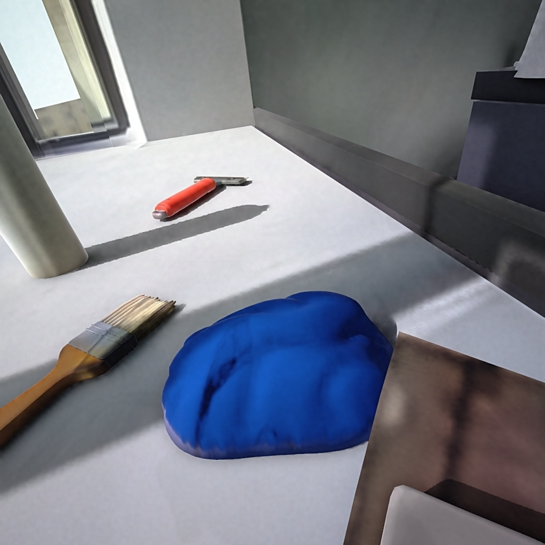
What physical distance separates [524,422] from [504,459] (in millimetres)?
11

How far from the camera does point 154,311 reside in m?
0.249

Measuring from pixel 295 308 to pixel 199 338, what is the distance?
54 millimetres

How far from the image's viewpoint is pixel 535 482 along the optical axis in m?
0.060

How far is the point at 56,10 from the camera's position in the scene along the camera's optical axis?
0.853 meters

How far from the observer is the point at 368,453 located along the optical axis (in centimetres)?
6.8

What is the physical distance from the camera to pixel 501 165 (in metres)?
0.312

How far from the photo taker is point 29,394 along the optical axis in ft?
0.625

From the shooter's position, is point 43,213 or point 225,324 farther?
point 43,213

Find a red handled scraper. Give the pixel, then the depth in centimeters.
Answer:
(203,184), 49.1 centimeters

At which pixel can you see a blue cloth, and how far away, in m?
(292,391), 0.143 m

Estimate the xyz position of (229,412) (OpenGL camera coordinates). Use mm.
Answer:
(-20, -66, -146)

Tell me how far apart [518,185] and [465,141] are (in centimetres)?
8.1

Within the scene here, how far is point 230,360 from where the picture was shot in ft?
0.492

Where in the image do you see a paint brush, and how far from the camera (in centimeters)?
[93, 349], 21.6 centimeters

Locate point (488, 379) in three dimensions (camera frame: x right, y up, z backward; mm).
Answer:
(55, -27, -79)

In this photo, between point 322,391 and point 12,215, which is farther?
point 12,215

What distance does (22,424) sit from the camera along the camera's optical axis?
18.1 centimetres

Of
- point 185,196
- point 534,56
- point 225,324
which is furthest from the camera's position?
point 185,196

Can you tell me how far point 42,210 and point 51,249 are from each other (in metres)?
0.040
